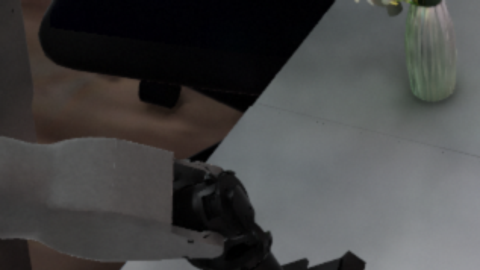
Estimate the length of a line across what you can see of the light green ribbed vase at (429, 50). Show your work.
Physical span ≈ 5.8 cm
Endpoints: (404, 50), (456, 50)
Apparent span = 456 − 404 = 52 px
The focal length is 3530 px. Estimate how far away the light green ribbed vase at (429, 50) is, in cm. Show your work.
Depth = focal length × physical span / apparent span = 3530 × 5.8 / 52 = 393.7 cm
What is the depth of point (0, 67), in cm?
383.0
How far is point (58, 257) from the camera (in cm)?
494.5
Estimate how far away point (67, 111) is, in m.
5.201
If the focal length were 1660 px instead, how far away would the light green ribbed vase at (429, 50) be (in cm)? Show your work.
Depth = focal length × physical span / apparent span = 1660 × 5.8 / 52 = 185.2 cm
